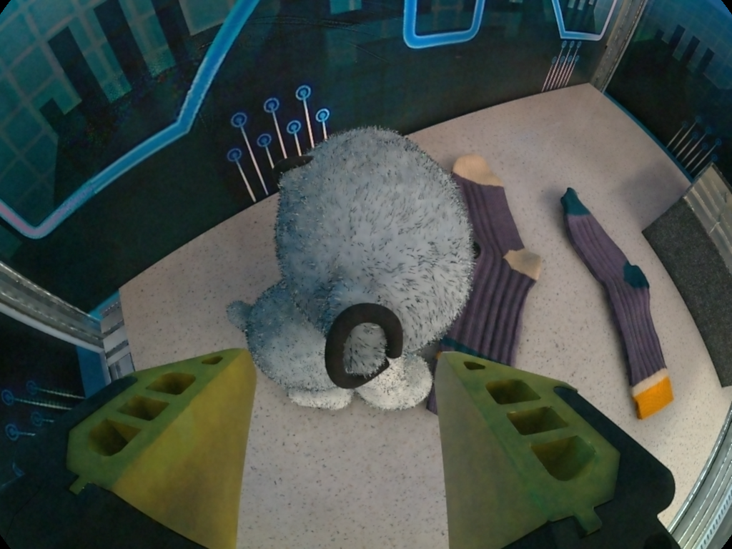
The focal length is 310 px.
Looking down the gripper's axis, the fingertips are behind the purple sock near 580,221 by 0.258 m.
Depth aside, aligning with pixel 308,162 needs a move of 0.019 m left and 0.045 m up.
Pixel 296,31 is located 0.288 m from the end effector's fingertips.
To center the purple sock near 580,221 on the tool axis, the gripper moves 0.286 m right and 0.041 m down.
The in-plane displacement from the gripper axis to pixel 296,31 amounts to 0.057 m left and 0.151 m up.
